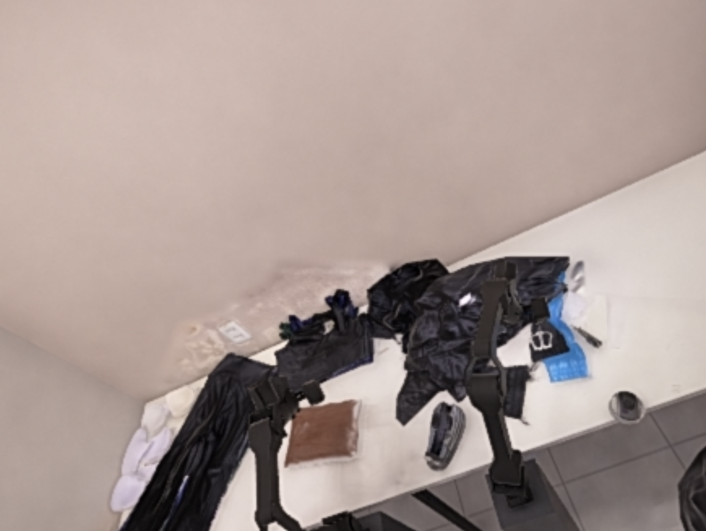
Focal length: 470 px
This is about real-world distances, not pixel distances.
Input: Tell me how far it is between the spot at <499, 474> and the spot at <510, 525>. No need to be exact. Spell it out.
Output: Sixteen centimetres.
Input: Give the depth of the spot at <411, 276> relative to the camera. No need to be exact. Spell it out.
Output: One hundred sixty-six centimetres.
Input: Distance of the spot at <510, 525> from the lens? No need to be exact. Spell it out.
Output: One hundred nine centimetres.
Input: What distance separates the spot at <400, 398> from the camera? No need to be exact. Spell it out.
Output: One hundred forty-seven centimetres.
